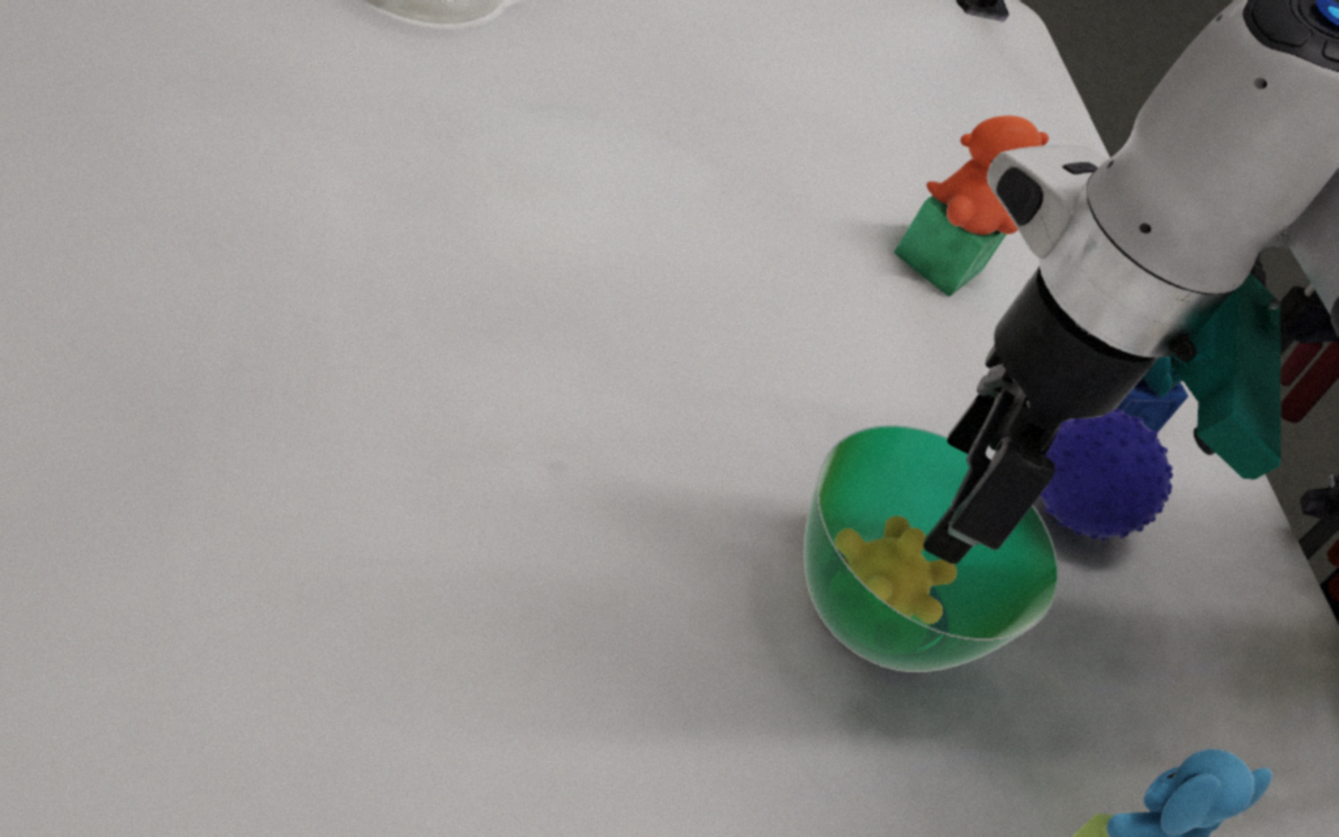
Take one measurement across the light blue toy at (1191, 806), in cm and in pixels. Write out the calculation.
Real span ≈ 3.9 cm
Opposite edges: (1166, 770), (1210, 833)
Span in pixels = √((1210 - 1166)² + (833 - 770)²) = 77 px
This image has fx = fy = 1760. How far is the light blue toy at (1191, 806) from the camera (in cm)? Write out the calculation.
Distance from the camera = focal length × real span / span in pixels = 1760 × 3.9 / 77 = 89.1 cm
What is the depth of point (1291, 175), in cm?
76.7
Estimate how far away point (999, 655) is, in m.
1.059
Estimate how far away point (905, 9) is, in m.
1.530
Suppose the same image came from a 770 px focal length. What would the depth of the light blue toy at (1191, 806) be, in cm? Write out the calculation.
Distance from the camera = focal length × real span / span in pixels = 770 × 3.9 / 77 = 39.0 cm
